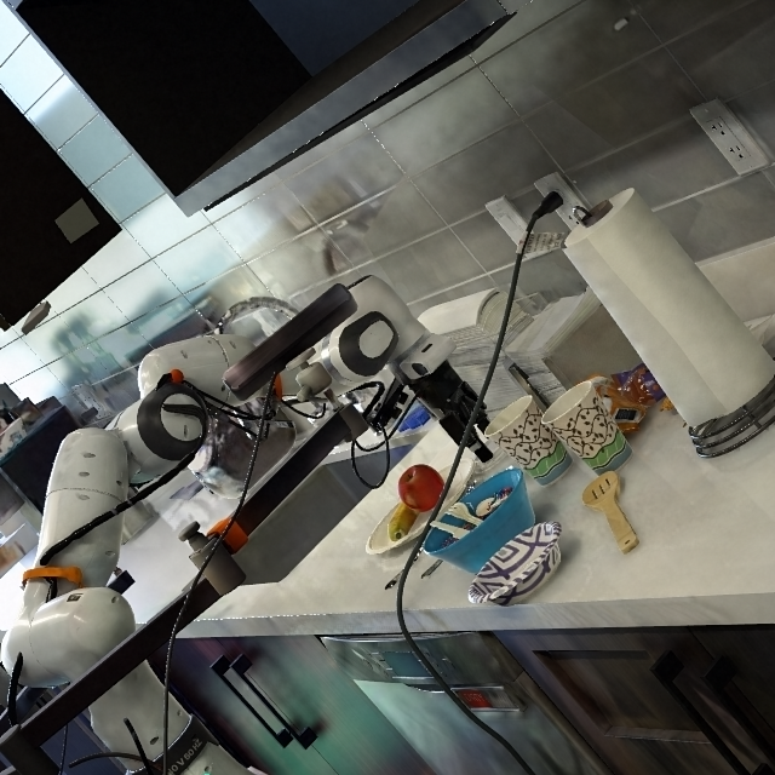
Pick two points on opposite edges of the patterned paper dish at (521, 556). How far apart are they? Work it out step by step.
Actual size ≈ 13.8 cm
Opposite edges: (486, 601), (561, 526)
Size in the image = √((561 - 486)² + (601 - 526)²) = 106 px
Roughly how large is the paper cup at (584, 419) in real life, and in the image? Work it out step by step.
Actual size ≈ 13.6 cm
Opposite edges: (560, 395), (628, 463)
Size in the image = √((628 - 560)² + (463 - 395)²) = 96 px
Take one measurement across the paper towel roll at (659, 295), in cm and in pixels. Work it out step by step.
Actual size ≈ 30.6 cm
Opposite edges: (594, 205), (740, 406)
Size in the image = √((740 - 594)² + (406 - 205)²) = 248 px
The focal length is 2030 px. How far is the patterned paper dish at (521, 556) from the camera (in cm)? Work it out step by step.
Depth = focal length × actual size / size in the image = 2030 × 13.8 / 106 = 264.3 cm
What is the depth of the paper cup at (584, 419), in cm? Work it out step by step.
Depth = focal length × actual size / size in the image = 2030 × 13.6 / 96 = 287.6 cm
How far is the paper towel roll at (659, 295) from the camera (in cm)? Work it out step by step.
Depth = focal length × actual size / size in the image = 2030 × 30.6 / 248 = 250.5 cm
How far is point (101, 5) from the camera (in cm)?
317.2
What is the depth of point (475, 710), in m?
2.948
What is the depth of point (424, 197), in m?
3.351
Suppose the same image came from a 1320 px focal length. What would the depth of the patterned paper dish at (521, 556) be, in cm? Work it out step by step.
Depth = focal length × actual size / size in the image = 1320 × 13.8 / 106 = 171.8 cm
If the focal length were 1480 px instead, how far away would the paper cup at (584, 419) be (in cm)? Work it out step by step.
Depth = focal length × actual size / size in the image = 1480 × 13.6 / 96 = 209.7 cm
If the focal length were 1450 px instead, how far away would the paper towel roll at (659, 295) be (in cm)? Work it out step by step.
Depth = focal length × actual size / size in the image = 1450 × 30.6 / 248 = 178.9 cm
